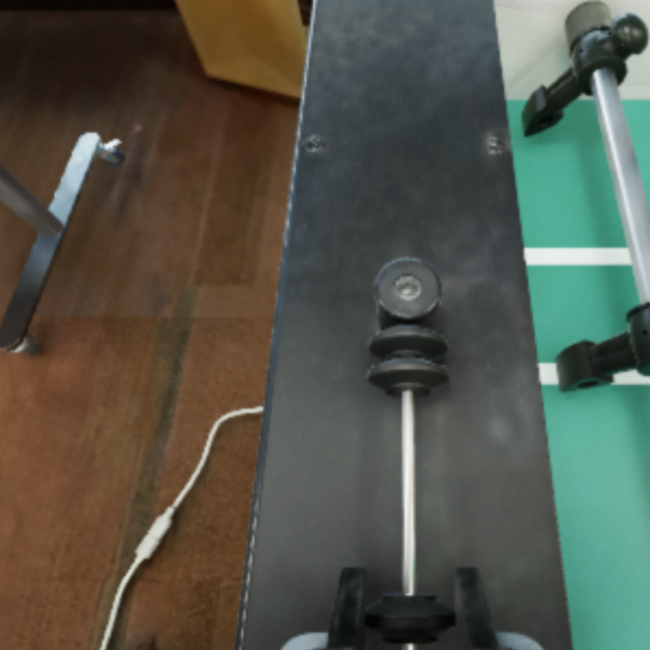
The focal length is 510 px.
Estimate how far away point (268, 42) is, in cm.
132.2
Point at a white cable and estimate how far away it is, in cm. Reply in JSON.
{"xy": [146, 546], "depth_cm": 93.9}
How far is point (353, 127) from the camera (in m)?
0.281
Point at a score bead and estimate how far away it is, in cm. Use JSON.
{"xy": [381, 616], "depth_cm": 15.2}
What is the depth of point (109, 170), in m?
1.364
